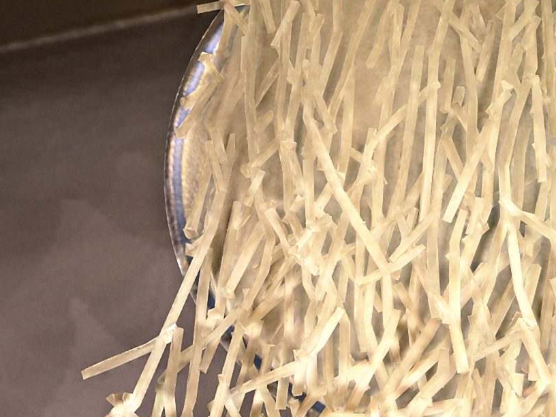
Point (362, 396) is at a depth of 22.2 centimetres.
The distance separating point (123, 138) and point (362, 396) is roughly 12.0 centimetres.
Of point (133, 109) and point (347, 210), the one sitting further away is point (133, 109).
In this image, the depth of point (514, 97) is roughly 23.6 centimetres.
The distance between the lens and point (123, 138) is 30.6 centimetres.
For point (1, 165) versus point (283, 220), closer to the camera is point (283, 220).
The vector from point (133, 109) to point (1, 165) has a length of 4.1 centimetres.
